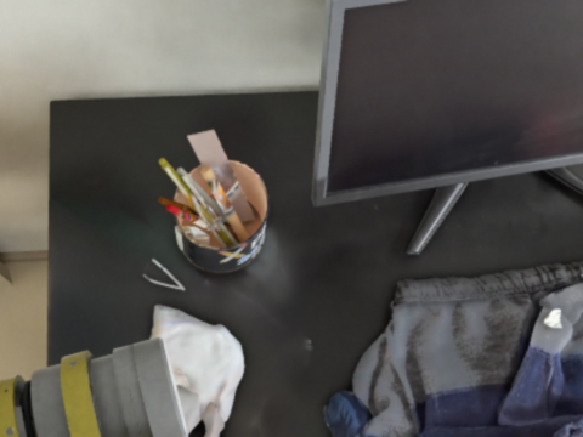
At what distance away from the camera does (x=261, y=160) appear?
0.928 metres

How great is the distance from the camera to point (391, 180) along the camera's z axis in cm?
81.6

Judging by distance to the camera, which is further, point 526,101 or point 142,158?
point 142,158

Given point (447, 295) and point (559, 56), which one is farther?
point (447, 295)

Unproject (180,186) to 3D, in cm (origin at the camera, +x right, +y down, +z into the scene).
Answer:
(-11.3, -3.3, 78.2)

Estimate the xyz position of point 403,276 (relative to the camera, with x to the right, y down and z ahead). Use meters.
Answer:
(0.130, 0.067, 0.904)

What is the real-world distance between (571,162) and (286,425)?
0.424 metres

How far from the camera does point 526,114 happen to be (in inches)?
30.09

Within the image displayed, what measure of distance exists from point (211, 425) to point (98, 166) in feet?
1.078

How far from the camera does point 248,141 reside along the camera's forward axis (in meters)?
0.933

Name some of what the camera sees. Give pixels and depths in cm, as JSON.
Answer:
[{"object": "light grey pen", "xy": [211, 204], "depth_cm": 83.4}]

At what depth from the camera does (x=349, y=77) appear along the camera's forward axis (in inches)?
25.76

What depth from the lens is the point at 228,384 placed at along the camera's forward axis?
83.1 cm

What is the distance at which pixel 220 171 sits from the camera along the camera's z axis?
32.39 inches

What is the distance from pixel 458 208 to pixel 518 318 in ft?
0.490

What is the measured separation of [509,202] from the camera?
37.14 inches

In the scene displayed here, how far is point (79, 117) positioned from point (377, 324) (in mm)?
431

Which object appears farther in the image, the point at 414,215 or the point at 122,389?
the point at 414,215
